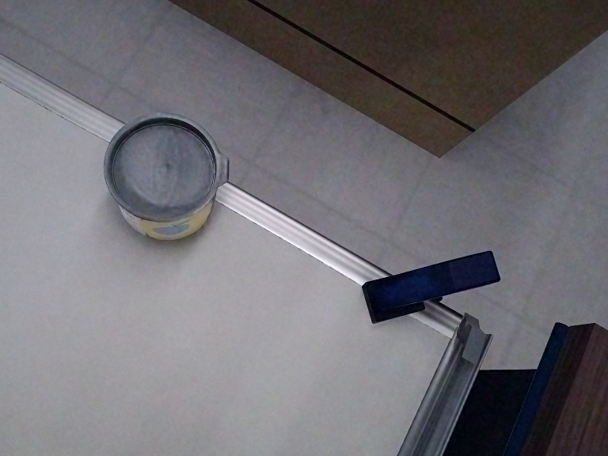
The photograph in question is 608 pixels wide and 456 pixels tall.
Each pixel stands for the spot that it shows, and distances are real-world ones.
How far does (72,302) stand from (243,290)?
10.4 centimetres

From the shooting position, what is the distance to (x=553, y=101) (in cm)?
134.3

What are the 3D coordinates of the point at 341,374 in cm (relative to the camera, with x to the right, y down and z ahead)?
(2.4, 9.4, 39.4)

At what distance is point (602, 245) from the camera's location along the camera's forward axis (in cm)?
128.4

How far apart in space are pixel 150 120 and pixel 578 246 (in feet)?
3.718

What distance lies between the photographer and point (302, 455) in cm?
37.9

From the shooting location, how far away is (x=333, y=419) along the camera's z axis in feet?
1.269

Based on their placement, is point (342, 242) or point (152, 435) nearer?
point (152, 435)

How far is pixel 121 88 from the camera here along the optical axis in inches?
46.42

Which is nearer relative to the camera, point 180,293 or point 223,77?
point 180,293

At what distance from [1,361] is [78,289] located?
59 mm

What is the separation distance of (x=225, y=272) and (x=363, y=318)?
0.313 ft

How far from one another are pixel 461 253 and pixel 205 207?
0.943 m

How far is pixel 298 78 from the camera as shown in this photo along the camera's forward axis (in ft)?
4.097

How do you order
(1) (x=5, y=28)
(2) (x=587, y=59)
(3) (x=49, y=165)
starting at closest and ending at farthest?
(3) (x=49, y=165) → (1) (x=5, y=28) → (2) (x=587, y=59)

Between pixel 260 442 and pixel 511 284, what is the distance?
0.959 meters

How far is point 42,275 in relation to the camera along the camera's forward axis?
37.6cm

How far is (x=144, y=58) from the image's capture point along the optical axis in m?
1.201

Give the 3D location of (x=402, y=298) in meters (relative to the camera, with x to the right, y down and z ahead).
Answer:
(0.063, 0.045, 0.392)

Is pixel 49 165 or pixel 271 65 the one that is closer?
pixel 49 165

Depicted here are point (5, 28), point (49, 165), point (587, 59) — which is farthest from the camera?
point (587, 59)

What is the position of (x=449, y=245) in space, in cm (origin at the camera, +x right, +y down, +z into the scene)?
(28.9, 3.5, 122.3)

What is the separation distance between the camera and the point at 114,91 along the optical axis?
3.855 feet
